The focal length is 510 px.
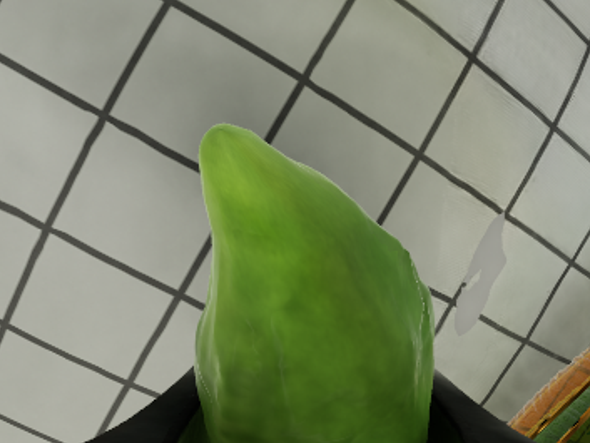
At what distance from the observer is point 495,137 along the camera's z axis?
173mm

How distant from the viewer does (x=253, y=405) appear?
67 mm

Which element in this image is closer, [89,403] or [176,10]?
[176,10]

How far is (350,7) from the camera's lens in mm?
148

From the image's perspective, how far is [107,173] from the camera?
0.14 m

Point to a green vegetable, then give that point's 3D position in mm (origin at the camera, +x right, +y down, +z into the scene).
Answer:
(325, 433), at (4, 30, 68)

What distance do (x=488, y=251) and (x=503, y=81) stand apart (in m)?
0.07

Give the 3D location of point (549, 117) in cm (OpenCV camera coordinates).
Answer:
(9.9, -3.8, 17.7)

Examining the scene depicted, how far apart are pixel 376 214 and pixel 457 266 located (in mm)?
42

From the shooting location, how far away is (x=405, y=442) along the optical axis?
0.251 feet

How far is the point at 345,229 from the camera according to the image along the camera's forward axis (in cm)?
6.8

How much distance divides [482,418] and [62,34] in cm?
14.4

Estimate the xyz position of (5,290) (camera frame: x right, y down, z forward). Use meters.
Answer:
(-0.094, 0.024, 0.147)

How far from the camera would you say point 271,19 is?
143 millimetres

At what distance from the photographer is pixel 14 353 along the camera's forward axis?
0.15 metres

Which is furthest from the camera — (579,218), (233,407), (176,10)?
(579,218)

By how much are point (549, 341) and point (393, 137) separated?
12.4 cm

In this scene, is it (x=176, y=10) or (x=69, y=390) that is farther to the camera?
(x=69, y=390)

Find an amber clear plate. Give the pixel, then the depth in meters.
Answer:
(555, 405), 0.173 meters
